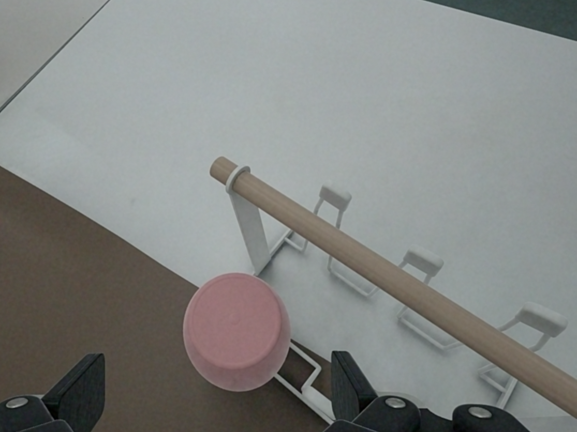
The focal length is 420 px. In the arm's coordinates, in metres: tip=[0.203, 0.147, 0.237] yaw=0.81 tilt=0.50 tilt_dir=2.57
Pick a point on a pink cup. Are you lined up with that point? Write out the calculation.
Pink cup: pixel (233, 351)
Where the gripper would land: (261, 395)
Error right in the image ≈ -0.004 m
Error up in the image ≈ 0.014 m
Image right, in the arm's axes = (cos(yaw), sin(yaw)) = (cos(0.81), sin(0.81)) = (0.689, 0.724)
Image up, in the arm's axes = (-sin(yaw), cos(yaw)) = (-0.724, 0.689)
Move = error right × image right + error up × image up = -0.004 × (0.689, 0.724) + 0.014 × (-0.724, 0.689) = (-0.013, 0.007) m
Target = tip + move = (0.203, 0.147) + (-0.013, 0.007) = (0.190, 0.154) m
Length of the move = √((-0.013)² + 0.007²) = 0.015 m
Lined up (within 0.02 m)? 0.015 < 0.02, so yes
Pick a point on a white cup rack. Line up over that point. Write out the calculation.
White cup rack: pixel (445, 312)
Where the gripper would land: (261, 395)
Error right in the image ≈ 0.103 m
Error up in the image ≈ 0.027 m
Image right, in the arm's axes = (cos(yaw), sin(yaw)) = (cos(0.81), sin(0.81)) = (0.689, 0.724)
Image up, in the arm's axes = (-sin(yaw), cos(yaw)) = (-0.724, 0.689)
Move = error right × image right + error up × image up = 0.103 × (0.689, 0.724) + 0.027 × (-0.724, 0.689) = (0.051, 0.093) m
Target = tip + move = (0.203, 0.147) + (0.051, 0.093) = (0.254, 0.240) m
Length of the move = √(0.051² + 0.093²) = 0.106 m
Already lined up (within 0.02 m)? 0.106 ≥ 0.02, so no
